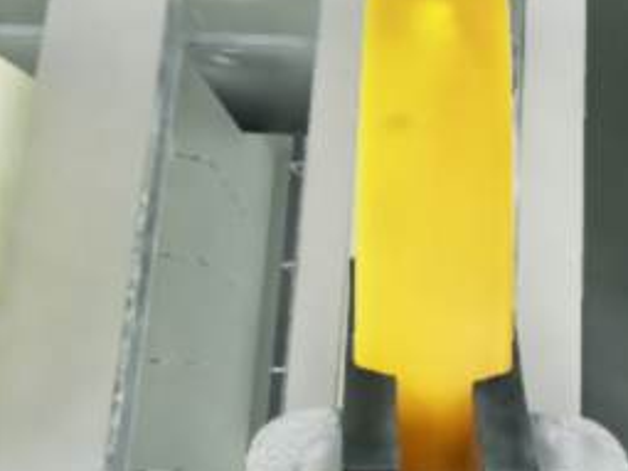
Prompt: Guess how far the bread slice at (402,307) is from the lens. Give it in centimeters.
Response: Looks like 9.1 centimeters.

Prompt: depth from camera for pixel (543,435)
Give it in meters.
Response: 0.087 meters or so.

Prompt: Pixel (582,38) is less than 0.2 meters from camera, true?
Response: Yep

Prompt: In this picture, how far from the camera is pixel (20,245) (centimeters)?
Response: Estimated at 16.5 centimeters.

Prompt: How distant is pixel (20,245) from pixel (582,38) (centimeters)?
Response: Roughly 13.5 centimeters.

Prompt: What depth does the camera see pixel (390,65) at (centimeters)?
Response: It's 9.8 centimeters away.

